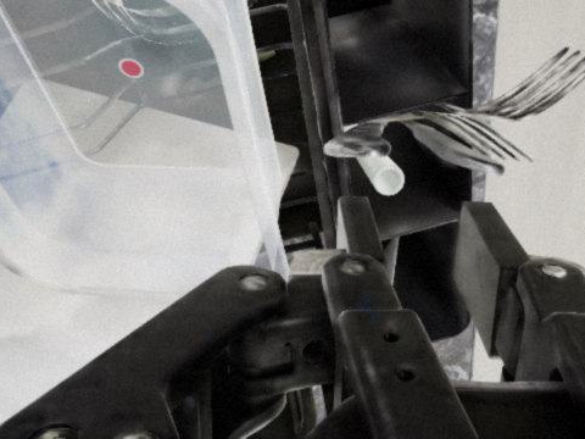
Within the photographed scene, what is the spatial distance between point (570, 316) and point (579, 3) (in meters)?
1.510

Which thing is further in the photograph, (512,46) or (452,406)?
(512,46)

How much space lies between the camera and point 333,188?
0.332 metres

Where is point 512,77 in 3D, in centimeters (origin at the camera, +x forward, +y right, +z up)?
(152.2, 48.6, 31.3)

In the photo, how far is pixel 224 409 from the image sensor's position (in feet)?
0.404

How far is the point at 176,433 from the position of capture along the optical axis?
0.084 metres

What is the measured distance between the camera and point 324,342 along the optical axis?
5.05 inches

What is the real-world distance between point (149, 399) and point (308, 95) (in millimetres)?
271

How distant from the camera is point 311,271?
137mm

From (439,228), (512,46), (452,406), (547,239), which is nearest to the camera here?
(452,406)

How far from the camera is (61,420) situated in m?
0.086

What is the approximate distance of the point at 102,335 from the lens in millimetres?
328

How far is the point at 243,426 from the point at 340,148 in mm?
104

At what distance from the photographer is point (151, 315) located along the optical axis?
0.331m

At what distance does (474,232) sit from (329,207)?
0.246 m

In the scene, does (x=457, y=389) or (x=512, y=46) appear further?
(x=512, y=46)

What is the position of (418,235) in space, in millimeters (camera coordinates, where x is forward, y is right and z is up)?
(456, 83, -11)
